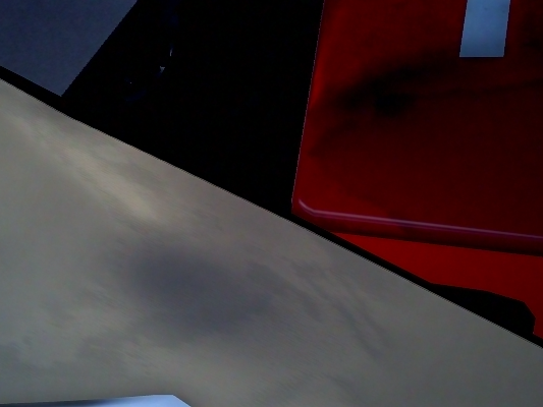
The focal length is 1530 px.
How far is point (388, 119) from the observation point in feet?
4.777

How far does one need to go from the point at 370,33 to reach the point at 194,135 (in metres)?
0.545

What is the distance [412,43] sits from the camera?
150.0cm

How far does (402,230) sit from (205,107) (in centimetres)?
68.1

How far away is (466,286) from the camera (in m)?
1.453

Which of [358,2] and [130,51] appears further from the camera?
[130,51]

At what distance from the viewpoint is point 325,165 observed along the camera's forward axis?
143.4cm

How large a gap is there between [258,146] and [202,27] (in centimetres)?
21.0

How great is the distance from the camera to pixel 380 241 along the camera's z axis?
55.95 inches

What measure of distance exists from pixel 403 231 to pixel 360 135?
4.24 inches

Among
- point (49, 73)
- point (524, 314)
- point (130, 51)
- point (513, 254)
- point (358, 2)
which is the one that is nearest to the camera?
point (513, 254)

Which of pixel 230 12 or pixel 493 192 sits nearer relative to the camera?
pixel 493 192

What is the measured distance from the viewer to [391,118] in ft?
4.778

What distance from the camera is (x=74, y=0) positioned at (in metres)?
1.675

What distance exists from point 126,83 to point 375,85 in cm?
60.3

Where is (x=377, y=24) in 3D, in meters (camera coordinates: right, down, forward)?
(0.105, -0.177, 1.513)

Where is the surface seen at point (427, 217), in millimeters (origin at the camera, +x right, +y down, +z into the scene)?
(143, 13, 1400)

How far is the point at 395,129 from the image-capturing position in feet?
4.756

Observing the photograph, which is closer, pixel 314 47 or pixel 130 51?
pixel 130 51

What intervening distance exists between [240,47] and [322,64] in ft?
1.961

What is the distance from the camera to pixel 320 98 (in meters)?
1.472

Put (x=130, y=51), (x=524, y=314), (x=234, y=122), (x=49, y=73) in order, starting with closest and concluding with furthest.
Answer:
(x=49, y=73) → (x=130, y=51) → (x=524, y=314) → (x=234, y=122)

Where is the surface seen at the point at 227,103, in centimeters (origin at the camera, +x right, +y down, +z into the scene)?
(-5.8, -13.4, 203.3)
